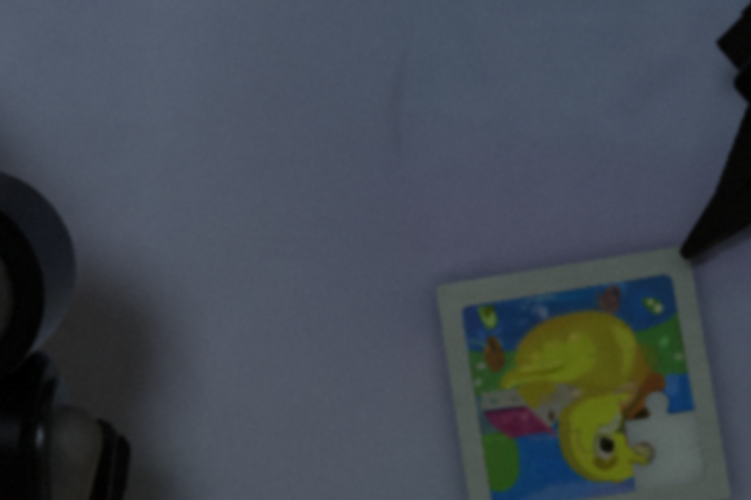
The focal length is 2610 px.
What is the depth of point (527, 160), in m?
1.11
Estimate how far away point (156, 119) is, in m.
1.12
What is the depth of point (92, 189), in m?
1.12
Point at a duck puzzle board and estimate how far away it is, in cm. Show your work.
Pixel: (687, 474)
Opposite edges: (456, 413), (709, 373)
Apparent span = √((709 − 456)² + (413 − 373)²) = 256 px
Real span ≈ 10.6 cm
Distance = focal length × real span / apparent span = 2610 × 10.6 / 256 = 108.1 cm
